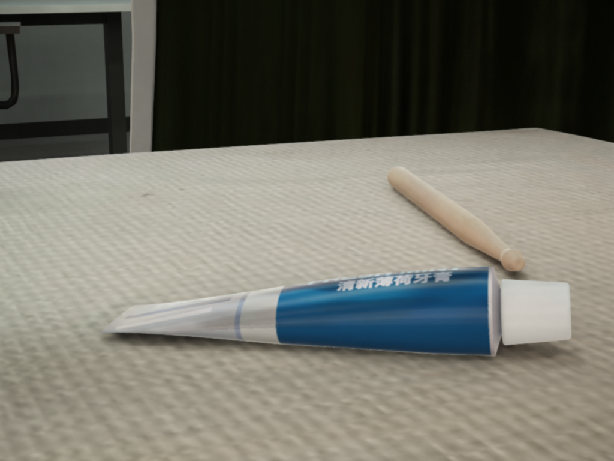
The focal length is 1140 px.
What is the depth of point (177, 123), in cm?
140.4
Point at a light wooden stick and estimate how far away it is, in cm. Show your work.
Position in the image: (444, 212)
Edge pixels: (449, 230), (464, 208)
Span in the image = sqrt((464 - 449)^2 + (230 - 208)^2) = 27 px
Real span: about 1.5 cm
Distance = focal length * real span / span in the image = 1140 * 1.5 / 27 = 63.3 cm
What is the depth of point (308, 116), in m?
1.304
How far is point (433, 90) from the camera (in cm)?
122.1
